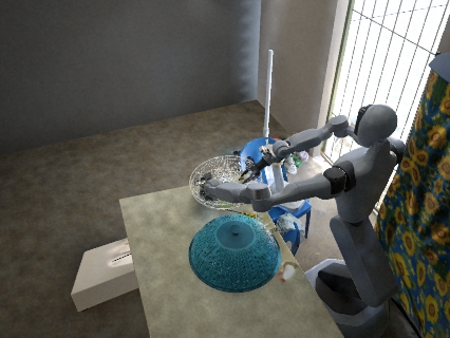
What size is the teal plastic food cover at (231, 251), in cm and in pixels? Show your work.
Actual size: about 41.5 cm
Endpoints: (205, 225), (264, 285)
Apparent size = sqrt((264 - 205)^2 + (285 - 225)^2) = 84 px
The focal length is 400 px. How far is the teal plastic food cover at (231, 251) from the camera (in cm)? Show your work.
Depth = focal length * actual size / apparent size = 400 * 41.5 / 84 = 197.6 cm
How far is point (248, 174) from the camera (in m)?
2.426
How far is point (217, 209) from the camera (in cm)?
225.4
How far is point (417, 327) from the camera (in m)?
2.342
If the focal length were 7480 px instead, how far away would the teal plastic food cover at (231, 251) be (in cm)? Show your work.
Depth = focal length * actual size / apparent size = 7480 * 41.5 / 84 = 3695.5 cm
